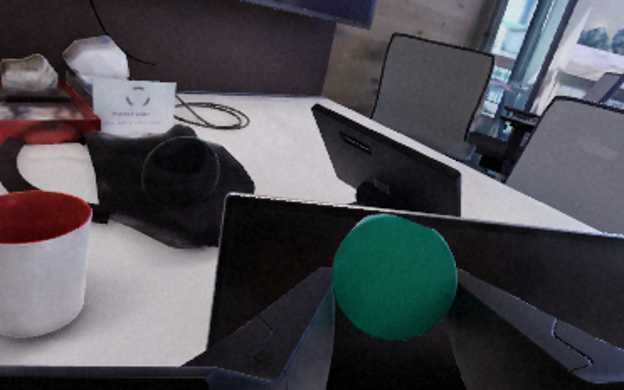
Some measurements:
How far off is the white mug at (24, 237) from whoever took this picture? 403 millimetres or so.
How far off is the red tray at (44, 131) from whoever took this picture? 708 millimetres or so.
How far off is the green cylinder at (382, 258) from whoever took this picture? 90 millimetres or so.
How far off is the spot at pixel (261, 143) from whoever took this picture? 936 millimetres or so.
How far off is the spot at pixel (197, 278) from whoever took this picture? 487 millimetres or so.
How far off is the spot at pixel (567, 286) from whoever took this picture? 265 millimetres or so.
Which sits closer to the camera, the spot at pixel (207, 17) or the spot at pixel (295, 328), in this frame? The spot at pixel (295, 328), I think.
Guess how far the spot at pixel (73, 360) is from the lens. Around 368 millimetres.
